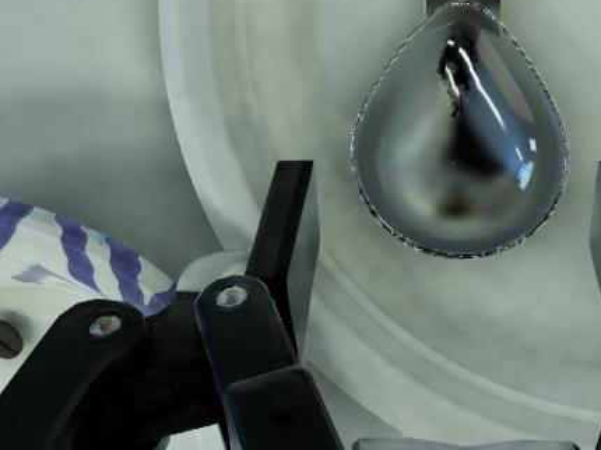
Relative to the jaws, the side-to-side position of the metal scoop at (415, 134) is 0.008 metres left.
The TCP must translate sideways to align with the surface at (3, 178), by 0.111 metres left.
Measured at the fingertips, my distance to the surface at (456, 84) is 0.036 metres.
